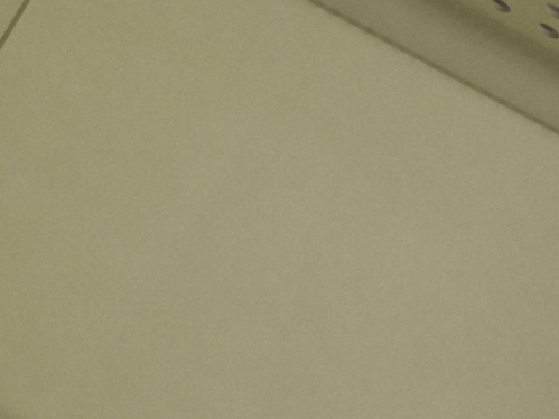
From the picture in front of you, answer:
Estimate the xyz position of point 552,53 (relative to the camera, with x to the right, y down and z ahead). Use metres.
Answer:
(0.078, -0.045, 0.691)

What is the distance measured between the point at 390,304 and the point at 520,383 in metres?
0.043

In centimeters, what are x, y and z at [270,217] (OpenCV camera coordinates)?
(-0.3, 0.2, 68.6)

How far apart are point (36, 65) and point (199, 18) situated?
49mm

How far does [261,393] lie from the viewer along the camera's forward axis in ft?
2.218

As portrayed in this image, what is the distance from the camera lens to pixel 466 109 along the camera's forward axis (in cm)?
69.2

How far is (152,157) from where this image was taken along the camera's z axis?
27.17 inches

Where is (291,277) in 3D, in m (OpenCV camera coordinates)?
(0.003, 0.019, 0.683)

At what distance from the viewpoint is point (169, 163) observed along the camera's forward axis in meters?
0.690

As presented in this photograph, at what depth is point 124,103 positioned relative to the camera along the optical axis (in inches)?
27.30

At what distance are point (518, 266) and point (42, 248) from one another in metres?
0.135

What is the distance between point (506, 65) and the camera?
69.7 centimetres

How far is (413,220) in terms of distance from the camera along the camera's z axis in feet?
2.250

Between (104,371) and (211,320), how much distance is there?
3.3cm

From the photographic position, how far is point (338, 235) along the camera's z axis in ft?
2.248

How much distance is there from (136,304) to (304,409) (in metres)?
0.056

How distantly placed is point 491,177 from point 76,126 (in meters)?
0.119

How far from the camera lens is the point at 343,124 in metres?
0.692
